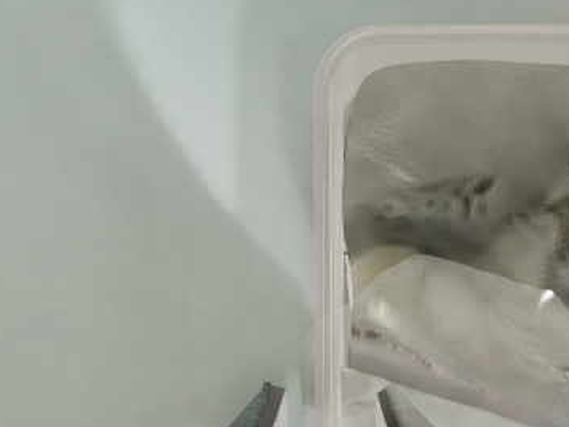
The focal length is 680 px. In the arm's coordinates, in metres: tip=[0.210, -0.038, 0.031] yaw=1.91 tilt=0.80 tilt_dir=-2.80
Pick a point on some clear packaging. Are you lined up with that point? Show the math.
Clear packaging: pixel (539, 147)
Spot straight below the gripper: (328, 377)
Gap right in the picture ≈ 0.046 m
Gap up in the picture ≈ 0.049 m
Picture right, in the arm's axes = (cos(yaw), sin(yaw)) = (cos(1.91), sin(1.91)) = (-0.333, 0.943)
Picture up, in the arm's axes = (-sin(yaw), cos(yaw)) = (-0.943, -0.333)
Move = gap right × picture right + gap up × picture up = 0.046 × (-0.333, 0.943) + 0.049 × (-0.943, -0.333) = (-0.062, 0.027) m
New position = tip + move = (0.210, -0.038) + (-0.062, 0.027) = (0.148, -0.011) m
Distance to move = √((-0.062)² + 0.027²) = 0.068 m
Lined up (within 0.02 m)? 0.068 ≥ 0.02, so no
